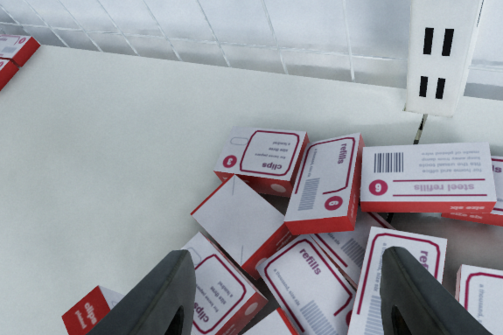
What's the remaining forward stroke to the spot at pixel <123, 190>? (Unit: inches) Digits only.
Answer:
6.0
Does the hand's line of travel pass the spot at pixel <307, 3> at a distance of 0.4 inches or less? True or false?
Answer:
False
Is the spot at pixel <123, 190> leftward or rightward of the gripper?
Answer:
left
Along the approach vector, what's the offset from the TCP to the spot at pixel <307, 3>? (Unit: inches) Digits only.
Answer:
10.5
